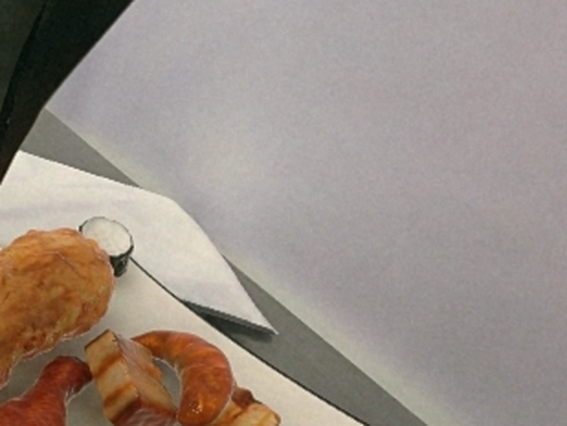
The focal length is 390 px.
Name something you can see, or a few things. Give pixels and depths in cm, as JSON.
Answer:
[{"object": "striped pork belly slice", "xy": [118, 368], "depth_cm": 12.4}, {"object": "orange shrimp", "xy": [215, 371], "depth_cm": 14.7}]

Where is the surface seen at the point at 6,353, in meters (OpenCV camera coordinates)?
(-0.092, 0.047, 0.104)

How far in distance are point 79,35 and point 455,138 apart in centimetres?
29.5

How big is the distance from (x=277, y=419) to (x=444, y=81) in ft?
0.875

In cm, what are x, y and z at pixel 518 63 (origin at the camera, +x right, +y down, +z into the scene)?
(13.5, -9.5, 31.0)

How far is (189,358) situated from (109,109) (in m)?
0.501

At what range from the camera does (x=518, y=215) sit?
0.994 ft

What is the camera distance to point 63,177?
0.298m

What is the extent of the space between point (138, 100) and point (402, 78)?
13.17 inches

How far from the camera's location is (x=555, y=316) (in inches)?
11.43

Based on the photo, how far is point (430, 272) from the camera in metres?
0.322

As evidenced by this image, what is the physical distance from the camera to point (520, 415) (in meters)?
0.293

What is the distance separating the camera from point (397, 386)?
0.325 m

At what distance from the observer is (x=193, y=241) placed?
1.038 feet

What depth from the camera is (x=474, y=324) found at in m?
0.308
